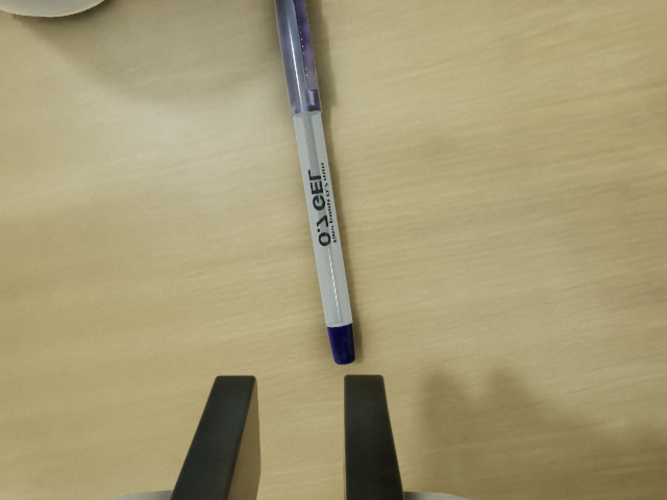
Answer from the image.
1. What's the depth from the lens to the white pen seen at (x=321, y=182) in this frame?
18.5 cm
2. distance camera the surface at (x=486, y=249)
19.2 cm
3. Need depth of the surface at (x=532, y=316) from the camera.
19.3 cm
